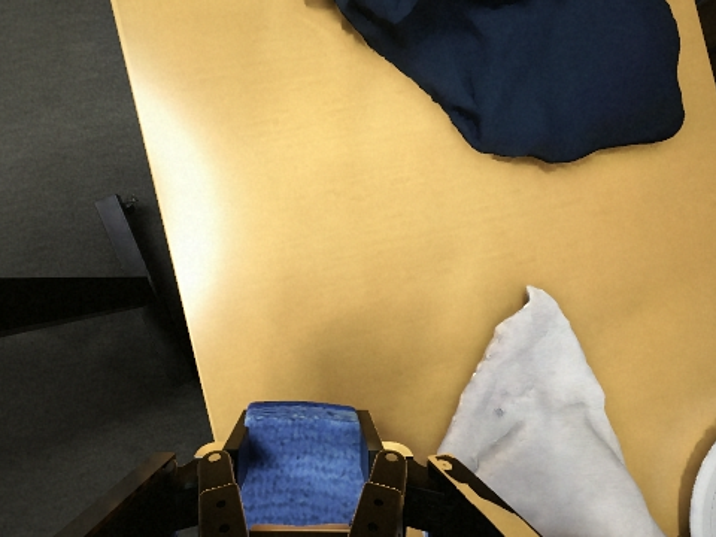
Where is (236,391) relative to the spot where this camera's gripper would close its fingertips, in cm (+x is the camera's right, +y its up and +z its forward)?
(-5.7, 0.1, 3.0)

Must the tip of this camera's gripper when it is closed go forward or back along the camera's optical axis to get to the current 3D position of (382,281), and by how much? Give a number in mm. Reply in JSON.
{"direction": "forward", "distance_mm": 59}

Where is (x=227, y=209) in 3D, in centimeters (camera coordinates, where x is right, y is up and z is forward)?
(-9.7, 4.3, 18.7)

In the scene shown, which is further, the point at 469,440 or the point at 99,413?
the point at 99,413

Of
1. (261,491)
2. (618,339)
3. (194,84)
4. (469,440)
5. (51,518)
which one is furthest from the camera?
(51,518)

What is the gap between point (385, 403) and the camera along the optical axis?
0.214 metres

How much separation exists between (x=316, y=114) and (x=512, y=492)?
280 millimetres

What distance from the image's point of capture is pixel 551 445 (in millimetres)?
208

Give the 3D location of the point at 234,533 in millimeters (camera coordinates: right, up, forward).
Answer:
(-34, -69, 69)

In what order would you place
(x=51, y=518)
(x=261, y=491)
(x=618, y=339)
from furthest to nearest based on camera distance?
(x=51, y=518) > (x=618, y=339) > (x=261, y=491)

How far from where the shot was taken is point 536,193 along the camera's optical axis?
24.8 centimetres

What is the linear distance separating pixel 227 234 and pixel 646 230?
329mm

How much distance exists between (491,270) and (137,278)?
846mm

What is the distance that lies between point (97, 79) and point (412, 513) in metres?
1.306

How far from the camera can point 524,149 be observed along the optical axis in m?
0.231

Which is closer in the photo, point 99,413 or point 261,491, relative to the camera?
point 261,491

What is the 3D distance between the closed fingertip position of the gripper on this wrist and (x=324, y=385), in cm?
4.7

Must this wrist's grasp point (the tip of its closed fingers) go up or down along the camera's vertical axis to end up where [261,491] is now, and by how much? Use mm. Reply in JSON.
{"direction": "down", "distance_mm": 20}

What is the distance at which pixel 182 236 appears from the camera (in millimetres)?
179

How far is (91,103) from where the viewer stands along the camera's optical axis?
2.507 feet

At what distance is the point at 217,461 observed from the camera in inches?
3.94

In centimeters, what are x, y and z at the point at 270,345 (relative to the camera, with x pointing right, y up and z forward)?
(-6.7, -5.5, 19.3)

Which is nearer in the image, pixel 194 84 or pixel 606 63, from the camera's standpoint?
pixel 194 84

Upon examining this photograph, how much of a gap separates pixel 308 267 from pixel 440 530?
0.489 ft

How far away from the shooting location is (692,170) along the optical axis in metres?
0.283

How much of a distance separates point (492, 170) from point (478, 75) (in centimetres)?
6.9

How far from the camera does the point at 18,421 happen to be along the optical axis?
0.692 metres
